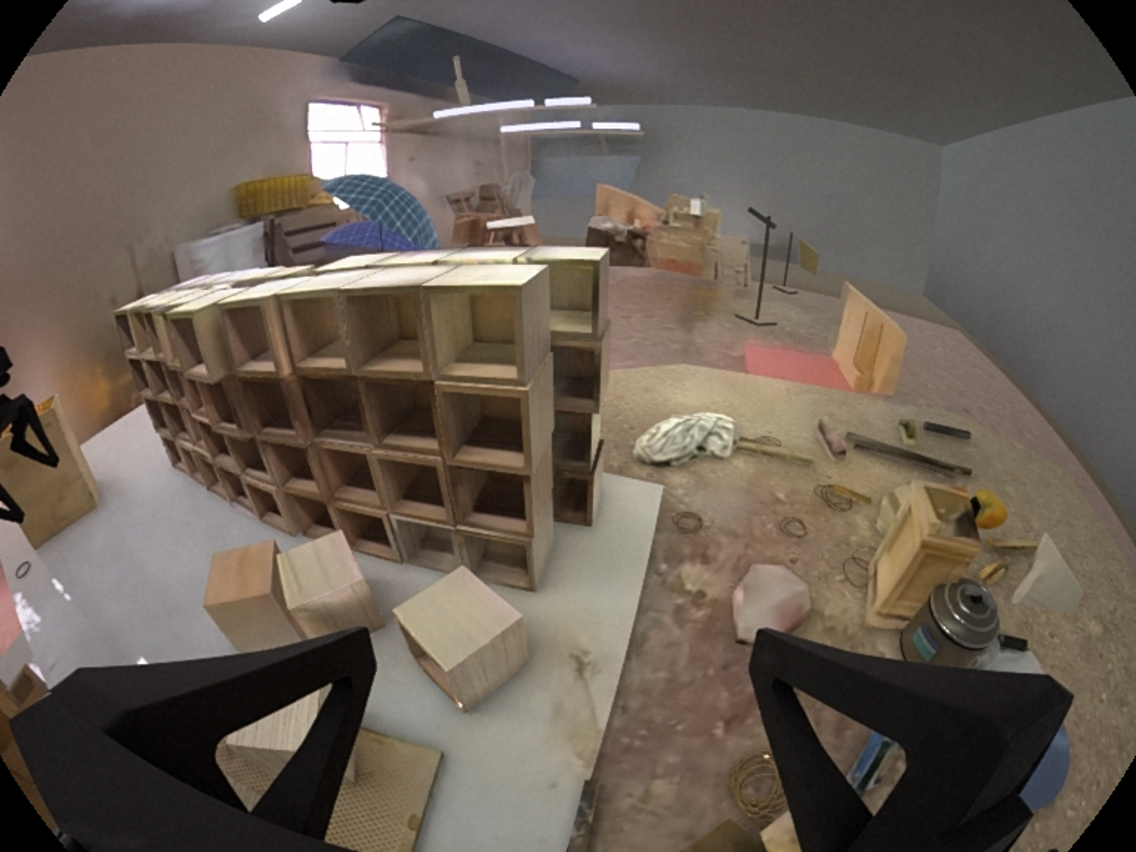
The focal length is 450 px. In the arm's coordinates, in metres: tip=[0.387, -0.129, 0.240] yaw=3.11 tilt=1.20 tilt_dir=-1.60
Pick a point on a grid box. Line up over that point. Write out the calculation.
Grid box: at (414, 416)
Spot straight below the gripper: (566, 835)
Gap right in the picture ~ -0.172 m
Gap up in the picture ~ 0.373 m
Picture right, in the arm's axes = (cos(yaw), sin(yaw)) = (cos(3.11), sin(3.11)) = (-1.000, 0.032)
Picture up, in the arm's axes = (-sin(yaw), cos(yaw)) = (-0.032, -1.000)
Move = gap right * picture right + gap up * picture up = -0.172 * (-1.000, 0.032) + 0.373 * (-0.032, -1.000) = (0.160, -0.379) m
Target = tip + move = (0.387, -0.129) + (0.160, -0.379) = (0.547, -0.508) m
Distance to move = sqrt(0.160**2 + (-0.379)**2) = 0.411 m
Lined up already (within 0.02 m)? 0.411 >= 0.02, so no
